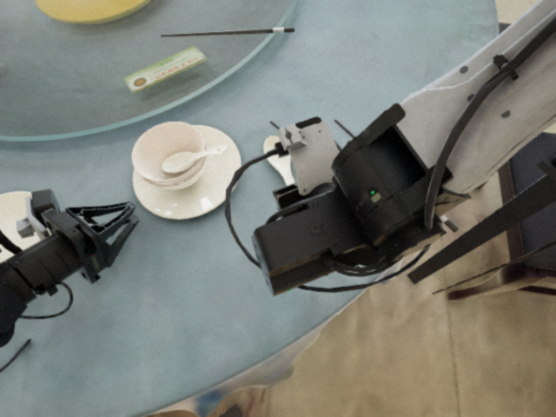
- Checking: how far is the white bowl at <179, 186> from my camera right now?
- 18.9 in
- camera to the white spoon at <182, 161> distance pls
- 20.1 in
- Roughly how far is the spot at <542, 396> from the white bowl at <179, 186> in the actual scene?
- 50.9 in
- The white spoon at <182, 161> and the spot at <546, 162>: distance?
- 20.8 in
